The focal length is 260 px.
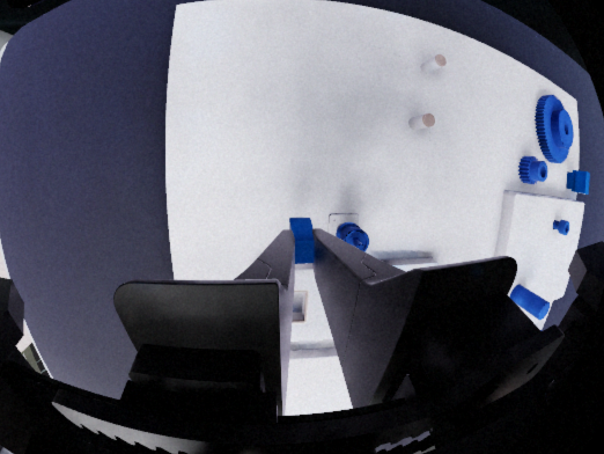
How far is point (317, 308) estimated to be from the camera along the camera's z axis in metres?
0.150

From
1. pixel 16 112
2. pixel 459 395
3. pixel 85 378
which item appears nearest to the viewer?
pixel 459 395

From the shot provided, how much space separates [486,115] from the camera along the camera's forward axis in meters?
0.143

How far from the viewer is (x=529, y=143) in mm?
153

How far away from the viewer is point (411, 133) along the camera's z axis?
0.141 m

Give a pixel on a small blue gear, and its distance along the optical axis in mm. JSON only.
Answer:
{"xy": [529, 171], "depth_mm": 147}

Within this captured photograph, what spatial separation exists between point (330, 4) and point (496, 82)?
13.4 centimetres

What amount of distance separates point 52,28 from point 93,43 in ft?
0.201

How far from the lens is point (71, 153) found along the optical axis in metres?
0.123

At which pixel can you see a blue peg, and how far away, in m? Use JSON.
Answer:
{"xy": [527, 302], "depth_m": 0.148}

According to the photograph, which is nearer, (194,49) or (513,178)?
(194,49)

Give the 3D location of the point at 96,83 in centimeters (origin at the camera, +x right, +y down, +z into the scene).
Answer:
(-13.1, -9.3, 11.5)

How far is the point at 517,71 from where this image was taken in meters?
0.138

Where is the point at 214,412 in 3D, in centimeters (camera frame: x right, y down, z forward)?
(-1.4, 3.1, 3.4)

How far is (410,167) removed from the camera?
0.145 metres

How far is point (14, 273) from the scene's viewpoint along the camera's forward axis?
0.436 ft

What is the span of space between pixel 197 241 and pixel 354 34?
0.153 meters

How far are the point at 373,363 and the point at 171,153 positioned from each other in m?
0.135

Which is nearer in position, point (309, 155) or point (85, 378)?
point (309, 155)
